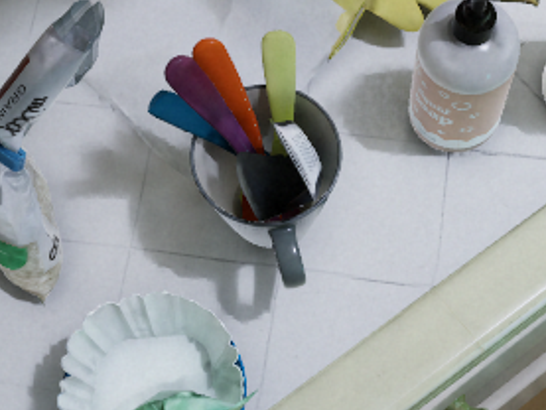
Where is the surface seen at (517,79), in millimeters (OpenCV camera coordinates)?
(181, -93, 880)

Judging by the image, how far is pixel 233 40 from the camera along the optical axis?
0.899 meters

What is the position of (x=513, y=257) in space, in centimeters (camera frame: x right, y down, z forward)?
(16.7, 3.6, 82.7)

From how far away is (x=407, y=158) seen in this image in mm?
862

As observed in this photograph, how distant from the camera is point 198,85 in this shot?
745 millimetres

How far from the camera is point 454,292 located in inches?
32.33

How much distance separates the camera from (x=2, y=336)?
0.831 m

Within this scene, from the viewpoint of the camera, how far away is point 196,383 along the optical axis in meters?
0.800

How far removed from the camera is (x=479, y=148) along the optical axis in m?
0.862

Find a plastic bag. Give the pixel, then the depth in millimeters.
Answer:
[0,192], 782 millimeters

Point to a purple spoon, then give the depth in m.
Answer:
[182,79], 0.737 m

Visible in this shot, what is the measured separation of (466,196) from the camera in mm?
850

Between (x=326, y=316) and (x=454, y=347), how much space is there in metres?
0.090
